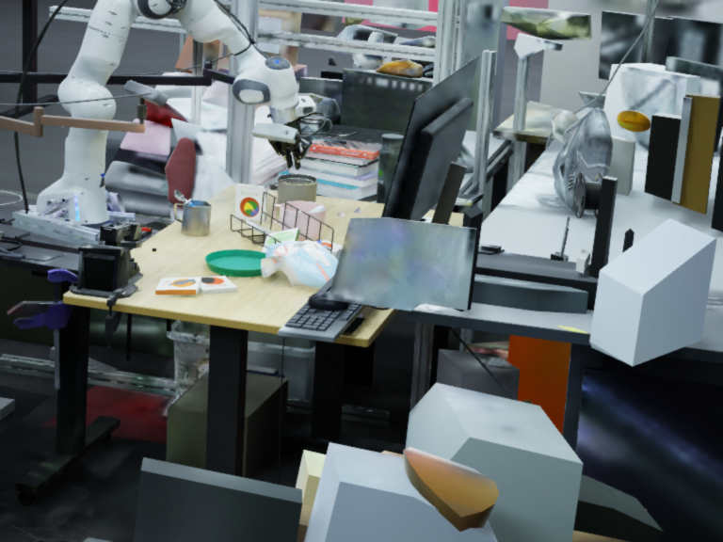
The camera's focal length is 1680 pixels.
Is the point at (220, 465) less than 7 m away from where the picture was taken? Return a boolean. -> True
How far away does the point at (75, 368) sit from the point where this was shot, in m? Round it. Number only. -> 4.7
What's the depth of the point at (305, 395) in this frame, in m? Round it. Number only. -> 5.4
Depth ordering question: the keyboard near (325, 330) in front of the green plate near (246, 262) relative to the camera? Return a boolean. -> True
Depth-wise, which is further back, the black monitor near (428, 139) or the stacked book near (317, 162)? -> stacked book
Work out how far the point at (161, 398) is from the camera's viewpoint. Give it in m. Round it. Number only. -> 5.5
